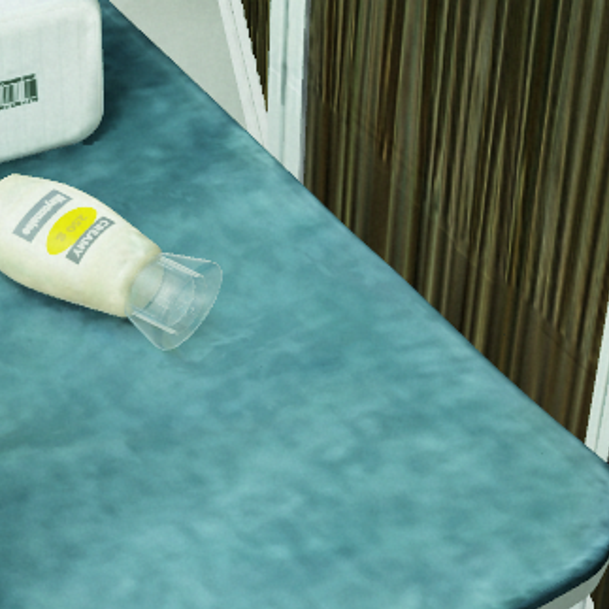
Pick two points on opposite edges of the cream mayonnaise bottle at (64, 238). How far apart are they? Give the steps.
Physical size: about 7.2 cm
Edge pixels: (38, 291), (87, 194)
Apparent size = sqrt((87 - 38)^2 + (291 - 194)^2) = 109 px
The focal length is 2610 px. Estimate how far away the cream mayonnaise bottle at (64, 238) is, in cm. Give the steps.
Distance = focal length * physical size / apparent size = 2610 * 7.2 / 109 = 172.4 cm
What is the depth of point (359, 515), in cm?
154.1
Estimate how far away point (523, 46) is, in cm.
199.3
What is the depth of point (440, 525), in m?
1.536
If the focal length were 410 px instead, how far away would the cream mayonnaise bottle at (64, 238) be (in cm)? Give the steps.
Distance = focal length * physical size / apparent size = 410 * 7.2 / 109 = 27.1 cm
